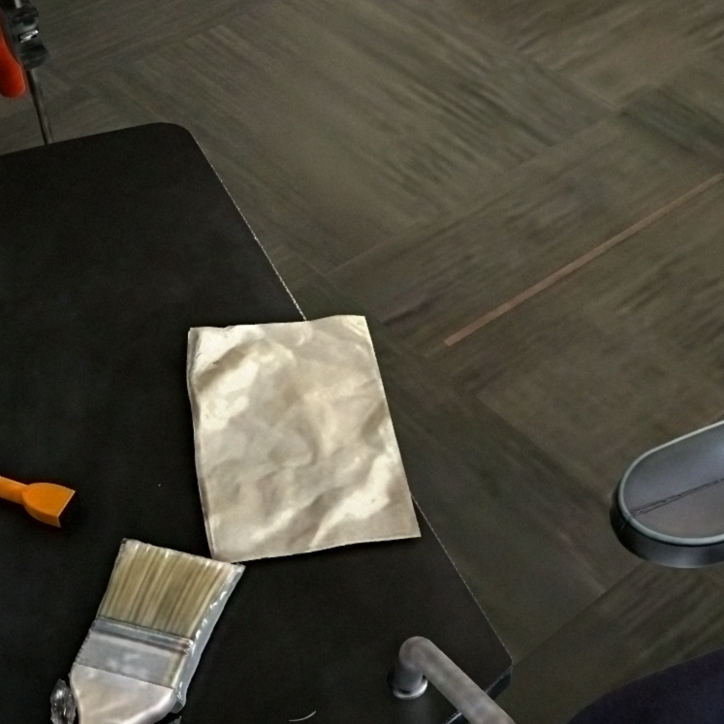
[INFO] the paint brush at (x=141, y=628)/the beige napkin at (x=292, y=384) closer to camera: The paint brush.
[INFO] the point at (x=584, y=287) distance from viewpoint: 73.6in.
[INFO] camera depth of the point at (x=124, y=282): 32.6in.
